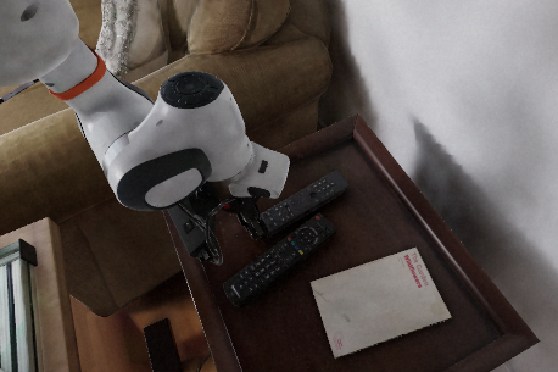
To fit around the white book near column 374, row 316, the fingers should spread 12.4 centimeters.
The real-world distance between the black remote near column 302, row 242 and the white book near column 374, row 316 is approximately 16.6 centimeters.
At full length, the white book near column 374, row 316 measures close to 18.5 centimeters.
